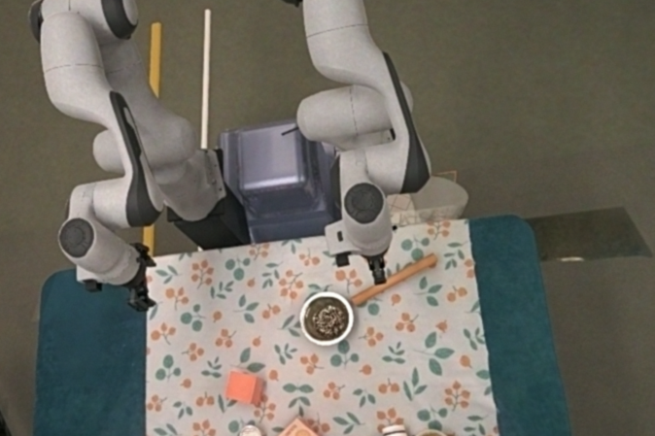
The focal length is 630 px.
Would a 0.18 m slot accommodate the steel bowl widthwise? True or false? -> true
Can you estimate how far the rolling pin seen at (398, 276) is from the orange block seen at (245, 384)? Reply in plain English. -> Looks like 0.48 m.
